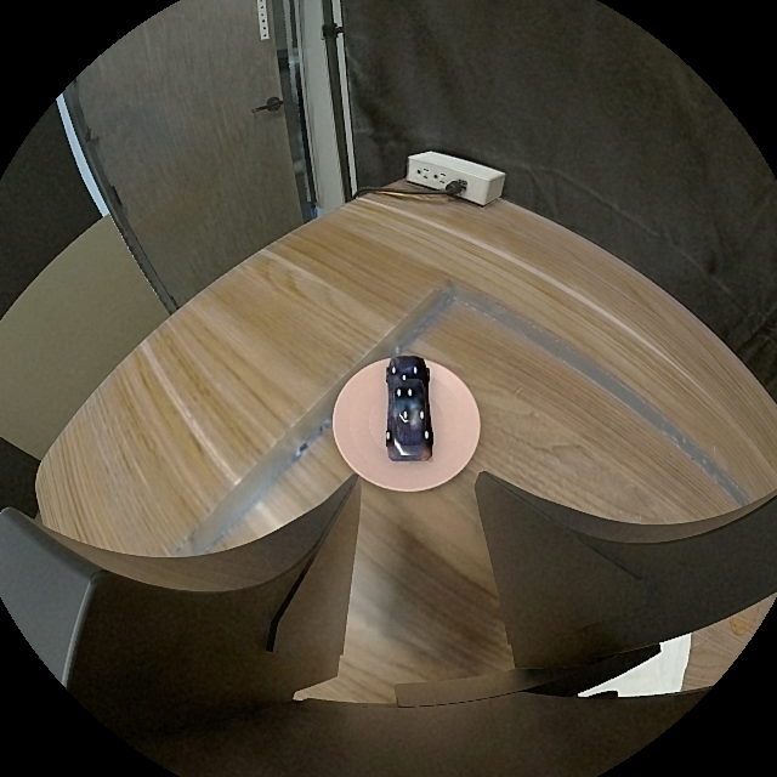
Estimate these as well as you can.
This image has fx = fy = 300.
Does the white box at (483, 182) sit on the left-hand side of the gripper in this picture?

no

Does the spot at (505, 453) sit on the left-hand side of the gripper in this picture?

no

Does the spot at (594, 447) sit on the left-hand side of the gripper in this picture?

no

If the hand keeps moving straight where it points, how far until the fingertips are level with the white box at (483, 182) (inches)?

14.8 in in the pointing direction.

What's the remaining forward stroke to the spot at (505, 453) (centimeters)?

That'd be 5.0 cm.

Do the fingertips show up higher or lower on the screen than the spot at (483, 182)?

The fingertips are lower in the shot.

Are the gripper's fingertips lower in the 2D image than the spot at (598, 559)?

No.

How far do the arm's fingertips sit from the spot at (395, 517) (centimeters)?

That's about 6.5 cm.

